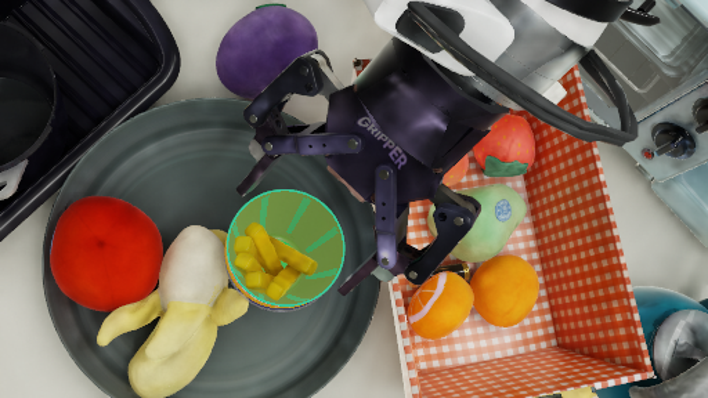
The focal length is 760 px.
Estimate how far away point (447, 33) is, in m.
0.33
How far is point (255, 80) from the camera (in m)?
0.59
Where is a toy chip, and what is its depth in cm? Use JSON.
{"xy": [285, 277], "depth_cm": 53.6}
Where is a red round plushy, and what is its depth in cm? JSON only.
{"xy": [109, 274], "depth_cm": 50.8}
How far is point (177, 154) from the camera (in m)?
0.61
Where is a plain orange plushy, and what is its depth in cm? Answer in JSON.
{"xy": [498, 283], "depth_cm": 59.3}
